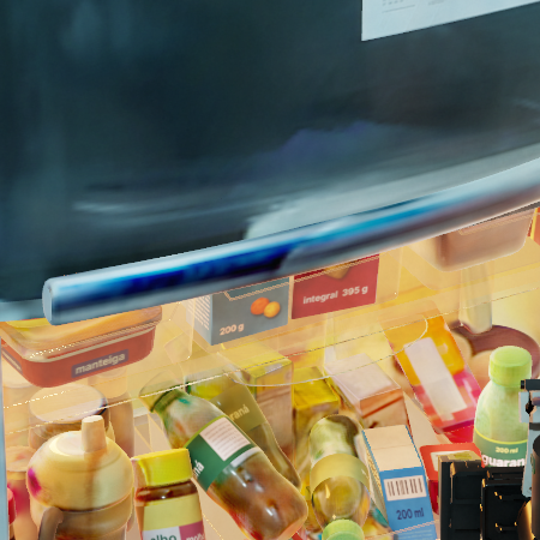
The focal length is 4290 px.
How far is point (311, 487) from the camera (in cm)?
324.2
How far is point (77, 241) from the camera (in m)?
2.69
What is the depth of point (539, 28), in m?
2.76
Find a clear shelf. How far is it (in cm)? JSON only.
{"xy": [353, 330], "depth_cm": 310.8}
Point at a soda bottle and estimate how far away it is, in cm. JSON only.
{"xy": [283, 515], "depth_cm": 317.3}
